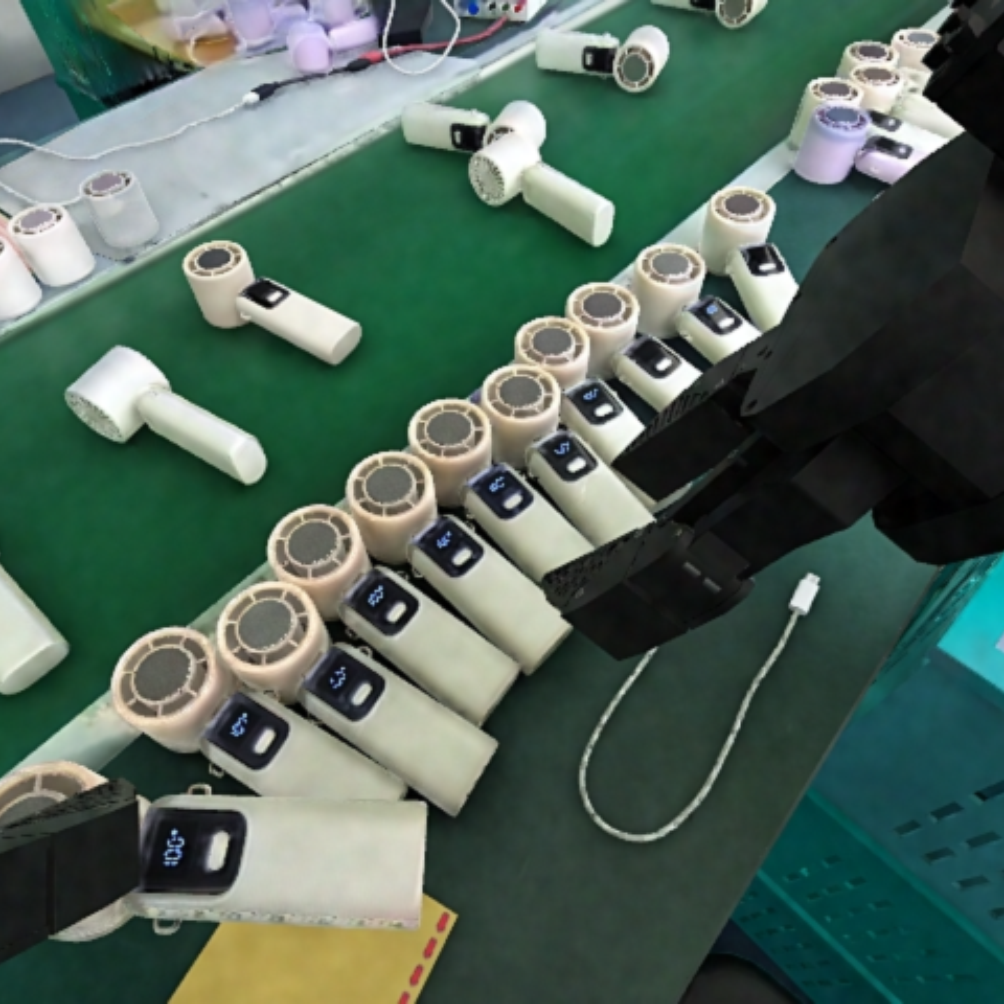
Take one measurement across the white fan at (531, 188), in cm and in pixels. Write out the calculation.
Physical span ≈ 15.5 cm
Endpoints: (481, 148), (600, 244)
Span in the image = √((600 - 481)² + (244 - 148)²) = 153 px
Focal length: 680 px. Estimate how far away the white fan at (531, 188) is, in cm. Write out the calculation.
Distance = focal length · physical span / span in the image = 680 · 15.5 / 153 = 68.9 cm
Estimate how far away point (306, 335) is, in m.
0.572
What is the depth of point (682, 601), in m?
0.189
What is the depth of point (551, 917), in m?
0.335
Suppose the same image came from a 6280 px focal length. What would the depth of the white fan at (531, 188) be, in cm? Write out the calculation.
Distance = focal length · physical span / span in the image = 6280 · 15.5 / 153 = 636.2 cm
